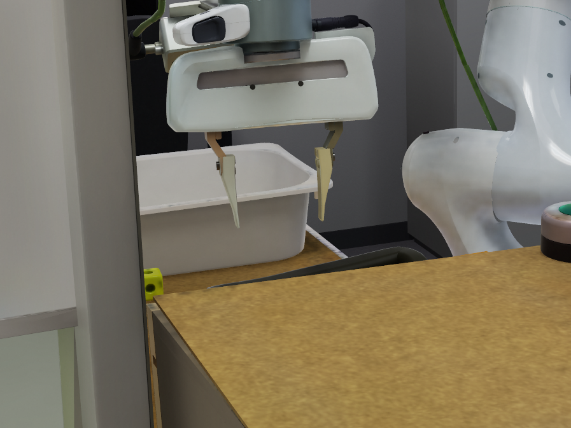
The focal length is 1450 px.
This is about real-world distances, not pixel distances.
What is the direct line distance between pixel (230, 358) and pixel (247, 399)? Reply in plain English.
The distance is about 7.7cm.
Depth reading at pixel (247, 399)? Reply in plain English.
Maybe 96.7cm.
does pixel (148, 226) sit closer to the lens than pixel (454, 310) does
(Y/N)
N
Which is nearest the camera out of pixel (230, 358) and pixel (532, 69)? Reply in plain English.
Pixel (230, 358) is nearer.
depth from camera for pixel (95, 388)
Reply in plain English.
Roughly 106.6cm from the viewpoint.
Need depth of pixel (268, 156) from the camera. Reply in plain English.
Close to 215.6cm.
